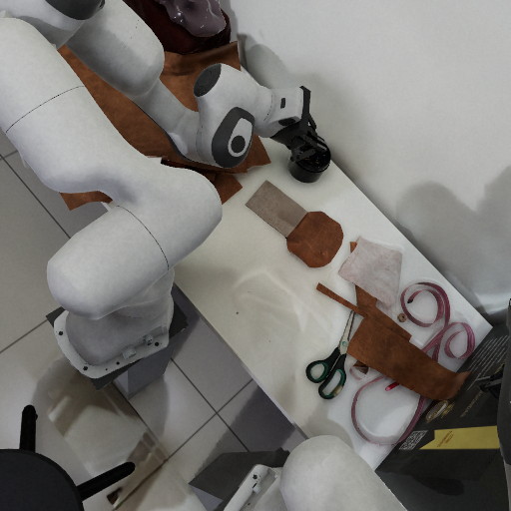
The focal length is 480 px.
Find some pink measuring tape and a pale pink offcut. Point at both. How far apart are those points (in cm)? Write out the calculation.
Pink measuring tape: pixel (436, 338), depth ≈ 106.6 cm
Pale pink offcut: pixel (363, 271), depth ≈ 109.1 cm
Offset across the image ≈ 21.3 cm
Depth offset = 109.1 - 106.6 = 2.5 cm
Straight-line distance = √(offset across the image² + depth offset²) = √(21.3² + 2.5²) = 21.4 cm
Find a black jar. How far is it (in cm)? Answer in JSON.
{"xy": [298, 170], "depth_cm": 111.8}
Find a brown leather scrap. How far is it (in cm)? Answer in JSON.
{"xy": [379, 340], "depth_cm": 103.6}
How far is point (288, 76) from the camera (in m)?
1.14
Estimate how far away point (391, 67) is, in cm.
92.3
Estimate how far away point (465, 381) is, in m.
0.98
